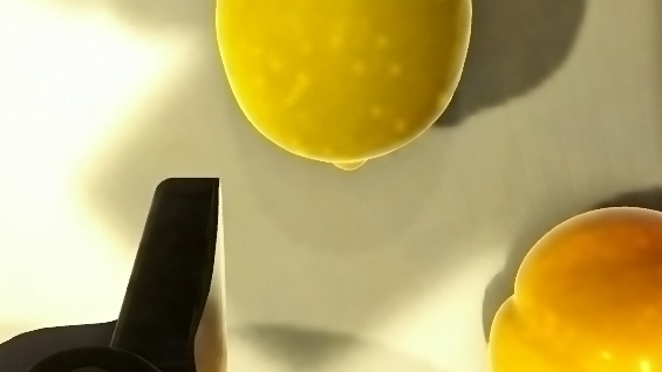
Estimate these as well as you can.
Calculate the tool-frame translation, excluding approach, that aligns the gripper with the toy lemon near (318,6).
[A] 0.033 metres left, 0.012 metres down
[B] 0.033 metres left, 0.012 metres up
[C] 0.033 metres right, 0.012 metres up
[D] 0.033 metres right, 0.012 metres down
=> A
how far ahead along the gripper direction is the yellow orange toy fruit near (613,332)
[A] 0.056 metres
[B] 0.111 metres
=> B
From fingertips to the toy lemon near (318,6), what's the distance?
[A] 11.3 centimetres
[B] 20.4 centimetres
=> A
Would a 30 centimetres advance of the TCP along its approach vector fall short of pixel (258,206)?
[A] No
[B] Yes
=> A
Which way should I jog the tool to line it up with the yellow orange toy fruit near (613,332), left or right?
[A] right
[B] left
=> A
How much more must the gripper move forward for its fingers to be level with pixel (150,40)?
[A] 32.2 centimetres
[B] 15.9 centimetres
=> B
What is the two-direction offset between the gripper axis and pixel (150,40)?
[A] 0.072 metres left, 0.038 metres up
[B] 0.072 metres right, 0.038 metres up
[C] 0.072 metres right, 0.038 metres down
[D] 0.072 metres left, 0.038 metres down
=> D
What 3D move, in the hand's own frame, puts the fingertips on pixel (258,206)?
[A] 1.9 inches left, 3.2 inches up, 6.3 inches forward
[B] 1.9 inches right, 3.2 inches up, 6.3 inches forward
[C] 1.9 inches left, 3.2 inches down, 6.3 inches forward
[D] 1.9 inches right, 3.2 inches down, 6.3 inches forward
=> C
